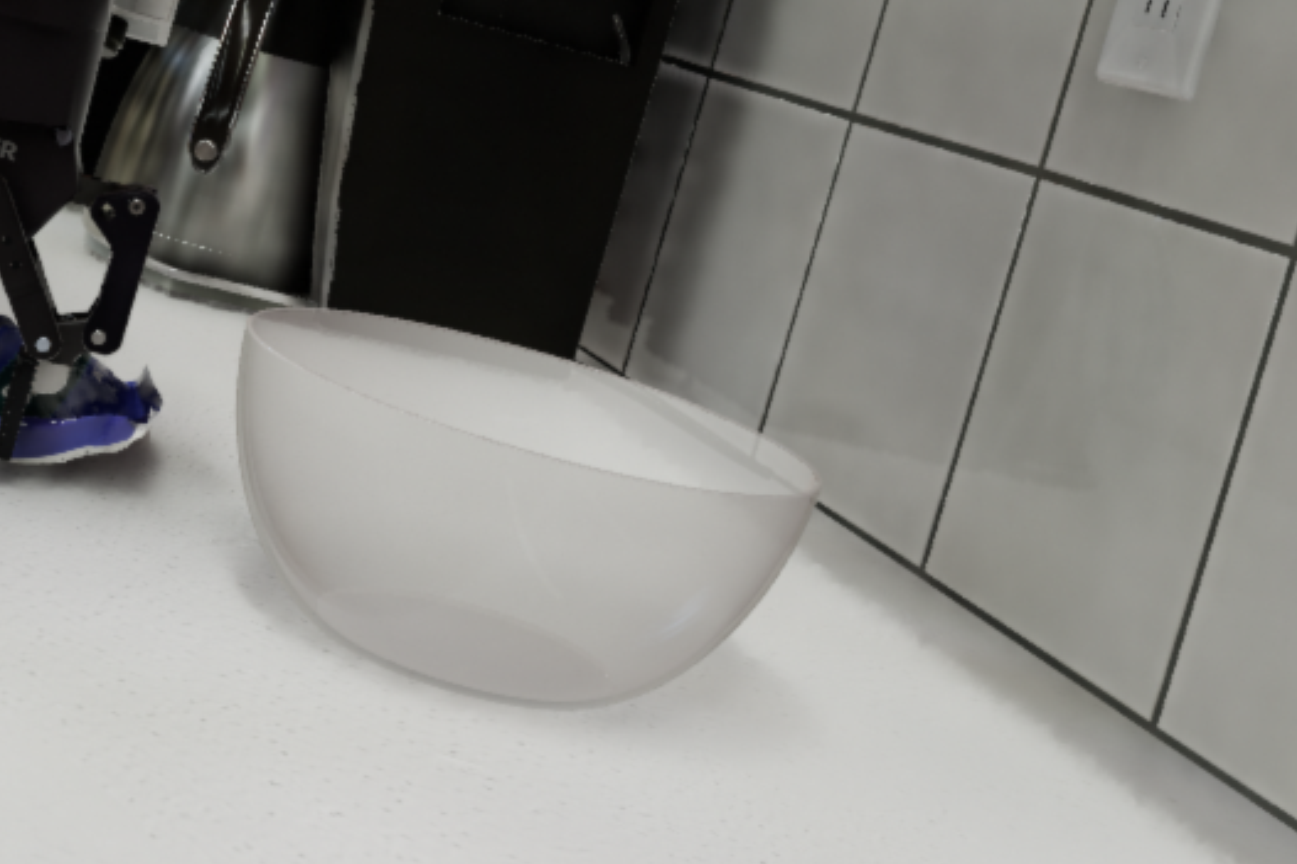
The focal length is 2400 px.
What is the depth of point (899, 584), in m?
1.13
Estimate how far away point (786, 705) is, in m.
0.85
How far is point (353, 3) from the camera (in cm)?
136.2
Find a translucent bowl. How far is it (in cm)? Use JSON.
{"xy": [532, 525], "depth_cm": 70.8}
